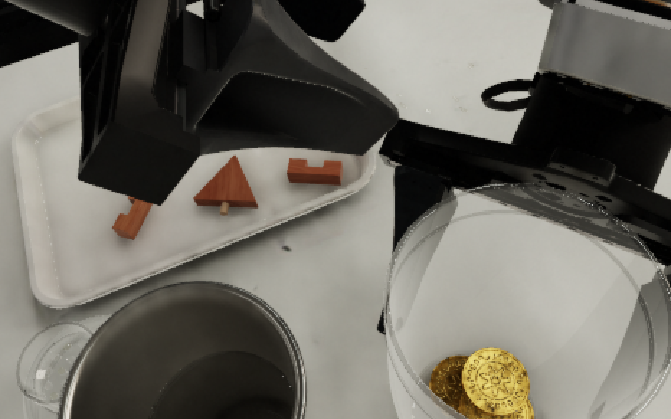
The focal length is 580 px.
straight-line distance the silver metal cup at (218, 376) to the wooden triangle at (233, 179)	16.1 cm.
the notched wooden stick at (128, 228) depth	37.3 cm.
lens-to-silver metal cup at (218, 376) distance	26.2 cm.
Euclidean distance the notched wooden stick at (128, 228) to the clear cup at (542, 295)	25.7 cm.
foreground pick, the clear cup at (542, 295) vs the wooden triangle at (233, 179)	The clear cup.
which farther the point at (252, 216) vs the point at (401, 123)	The point at (252, 216).
